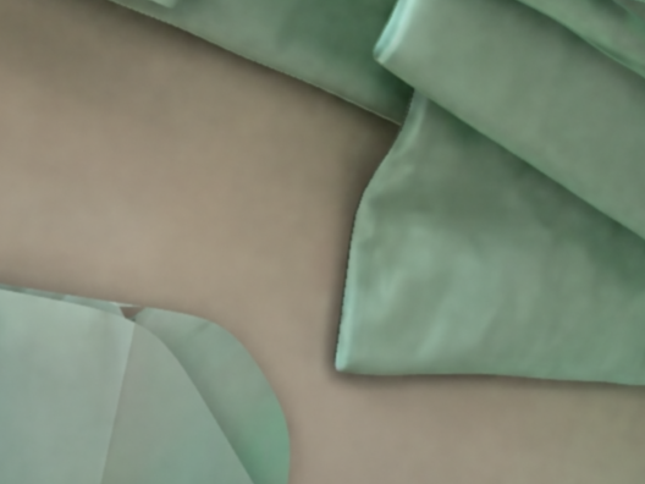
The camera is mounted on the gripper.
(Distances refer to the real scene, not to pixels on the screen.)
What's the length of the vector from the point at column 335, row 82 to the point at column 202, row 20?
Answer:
approximately 7.2 cm
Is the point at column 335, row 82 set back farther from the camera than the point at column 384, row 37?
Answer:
yes
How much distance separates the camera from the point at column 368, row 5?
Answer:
approximately 36.6 cm
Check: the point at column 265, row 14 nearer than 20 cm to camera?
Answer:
no
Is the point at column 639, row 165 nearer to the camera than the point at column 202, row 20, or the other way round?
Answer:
the point at column 202, row 20
